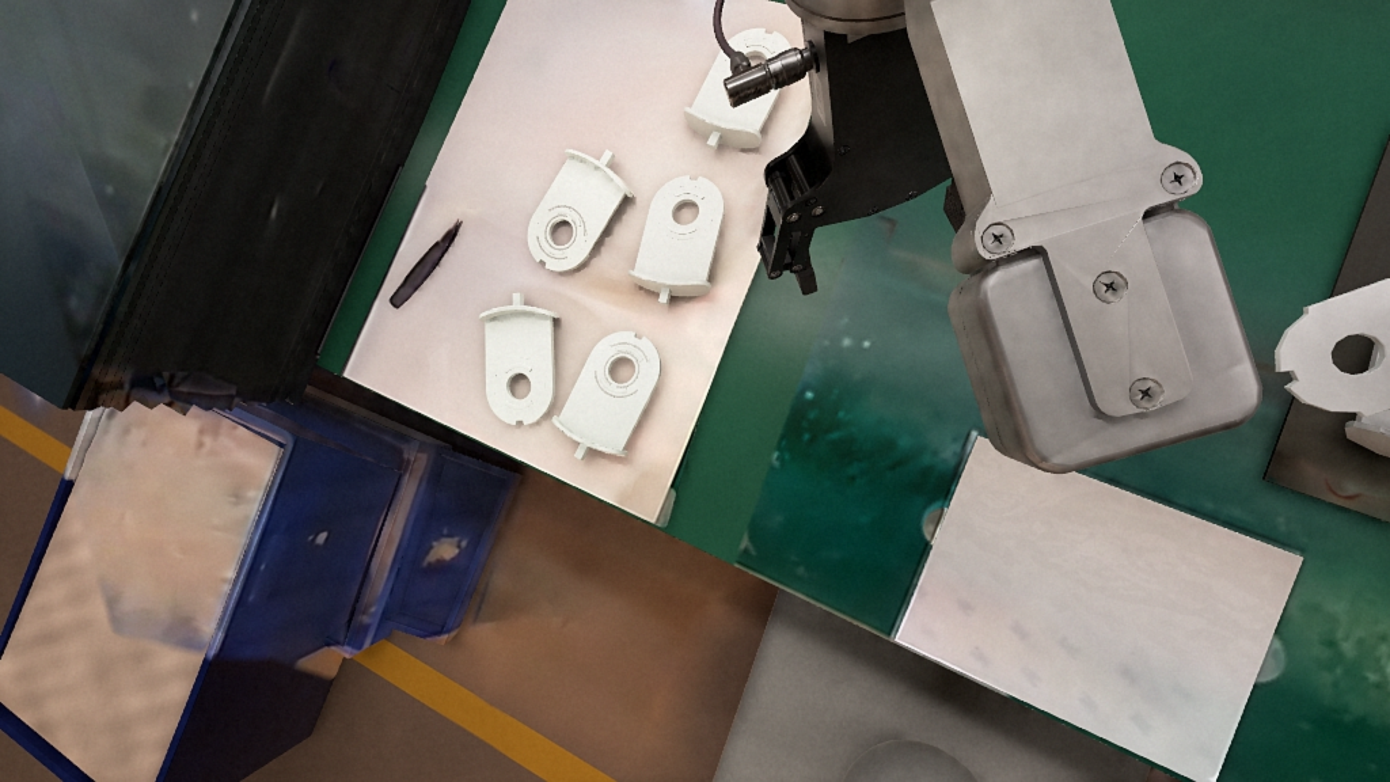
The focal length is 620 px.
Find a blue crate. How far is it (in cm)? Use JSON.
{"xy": [452, 569], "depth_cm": 125.3}
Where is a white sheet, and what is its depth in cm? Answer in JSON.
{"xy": [1101, 568], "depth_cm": 35.7}
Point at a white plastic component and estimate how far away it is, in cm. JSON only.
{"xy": [574, 194], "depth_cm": 45.6}
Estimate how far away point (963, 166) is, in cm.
12.2
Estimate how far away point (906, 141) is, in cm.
22.2
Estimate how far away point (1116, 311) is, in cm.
11.0
